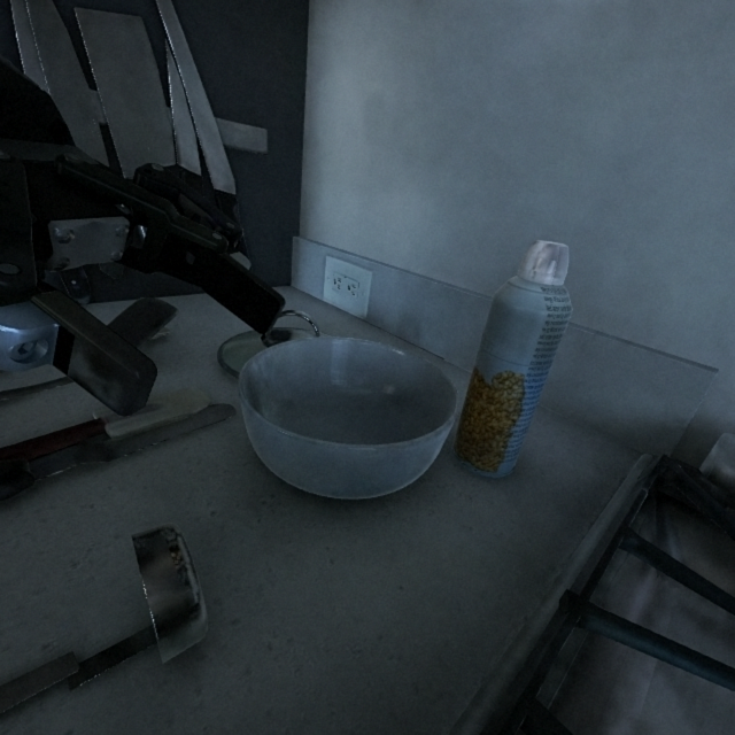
<question>is the camera less than 9.4 inches away from the steel ladle at pixel 187,612</question>
<answer>Yes.</answer>
<question>Work out how far the grey bowl at pixel 340,417 is from the camera's viewpoint. (in inches)</question>
<answer>It's 14.5 inches away.</answer>
<question>Which is farther away in this picture, the dark red handled utensil at pixel 173,407 or the spot at pixel 75,90?</question>
<answer>I think the spot at pixel 75,90.</answer>
<question>Does the spot at pixel 346,479 or the spot at pixel 165,7 sit farther from the camera?</question>
<answer>The spot at pixel 165,7, it's more distant.</answer>
<question>From the camera, how far is the offset spreader at pixel 17,473, in inches?</question>
<answer>I'd say 9.7 inches.</answer>
<question>In this image, which is closer: the spot at pixel 260,219 or the bottle at pixel 532,315?</question>
<answer>Pretty sure it's the bottle at pixel 532,315.</answer>
<question>Which is farther from the spot the photo was taken from, the spot at pixel 10,365 or the spot at pixel 124,28?</question>
<answer>I'd go with the spot at pixel 124,28.</answer>
<question>How far off is the spot at pixel 187,70 from whoever took this picture, in inches?</question>
<answer>20.6 inches.</answer>
